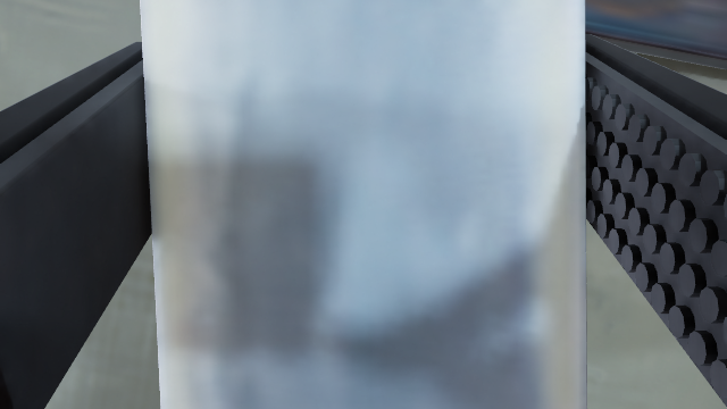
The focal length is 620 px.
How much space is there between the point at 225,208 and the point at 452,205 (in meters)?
0.030

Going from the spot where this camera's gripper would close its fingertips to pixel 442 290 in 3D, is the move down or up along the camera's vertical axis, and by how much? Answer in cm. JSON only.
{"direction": "down", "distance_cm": 3.1}

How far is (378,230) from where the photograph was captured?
0.083 meters

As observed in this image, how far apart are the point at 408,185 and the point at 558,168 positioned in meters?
0.020

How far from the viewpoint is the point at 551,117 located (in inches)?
3.25

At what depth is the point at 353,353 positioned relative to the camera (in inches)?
3.33

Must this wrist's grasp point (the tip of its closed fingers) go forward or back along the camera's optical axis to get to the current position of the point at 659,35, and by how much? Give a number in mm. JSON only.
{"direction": "forward", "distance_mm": 75}

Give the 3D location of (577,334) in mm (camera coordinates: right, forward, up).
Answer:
(29, 85, -18)

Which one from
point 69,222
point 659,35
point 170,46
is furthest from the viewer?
point 659,35

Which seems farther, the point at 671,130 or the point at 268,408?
the point at 268,408

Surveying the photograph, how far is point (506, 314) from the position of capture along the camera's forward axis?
0.084m

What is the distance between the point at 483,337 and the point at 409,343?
0.033 feet

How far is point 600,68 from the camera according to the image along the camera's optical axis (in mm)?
82

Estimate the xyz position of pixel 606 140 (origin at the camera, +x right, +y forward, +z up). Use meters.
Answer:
(0.030, 0.078, 0.008)

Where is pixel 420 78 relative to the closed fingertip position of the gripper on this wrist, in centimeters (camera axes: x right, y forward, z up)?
(0.7, -2.8, -0.3)

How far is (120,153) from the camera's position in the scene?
7.4 cm

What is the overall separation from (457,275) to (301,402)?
0.027 metres

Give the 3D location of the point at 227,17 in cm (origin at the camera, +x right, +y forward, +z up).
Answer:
(-1.8, 8.1, 2.4)

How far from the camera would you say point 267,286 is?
0.084 meters

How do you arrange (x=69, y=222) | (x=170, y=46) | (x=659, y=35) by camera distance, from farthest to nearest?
(x=659, y=35)
(x=170, y=46)
(x=69, y=222)

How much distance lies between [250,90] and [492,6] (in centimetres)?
3.4

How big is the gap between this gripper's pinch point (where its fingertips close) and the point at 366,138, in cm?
2.9

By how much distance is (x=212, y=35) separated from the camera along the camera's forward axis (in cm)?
8.1

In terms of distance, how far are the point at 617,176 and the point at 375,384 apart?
0.041 m

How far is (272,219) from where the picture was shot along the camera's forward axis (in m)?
0.083

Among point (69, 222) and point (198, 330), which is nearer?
point (69, 222)
